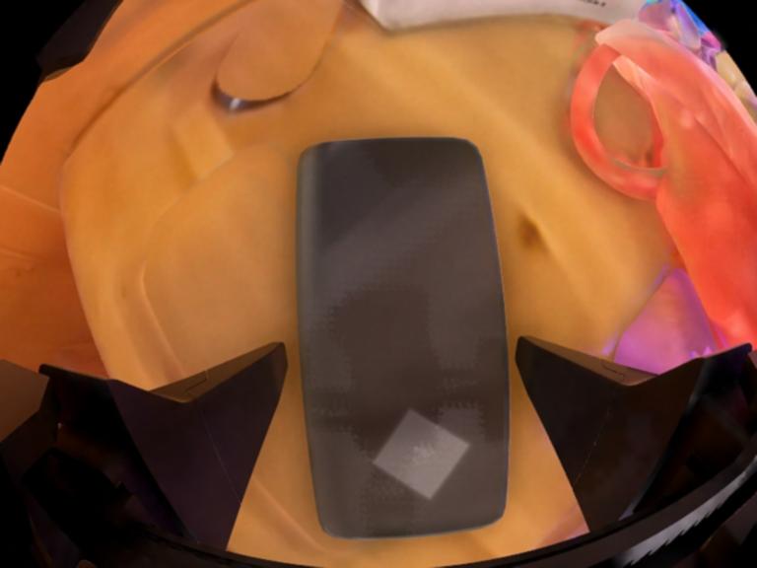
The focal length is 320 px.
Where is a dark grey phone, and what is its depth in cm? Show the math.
Pixel: (372, 203)
Edge pixels: (298, 344), (506, 330)
Apparent size = √((506 - 298)² + (344 - 330)²) = 208 px
Physical size ≈ 7.3 cm
Distance = focal length · physical size / apparent size = 320 · 7.3 / 208 = 11.2 cm
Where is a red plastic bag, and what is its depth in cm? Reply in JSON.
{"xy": [685, 100], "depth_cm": 7.9}
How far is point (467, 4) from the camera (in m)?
0.127
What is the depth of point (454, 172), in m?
0.114
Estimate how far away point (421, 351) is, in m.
0.105
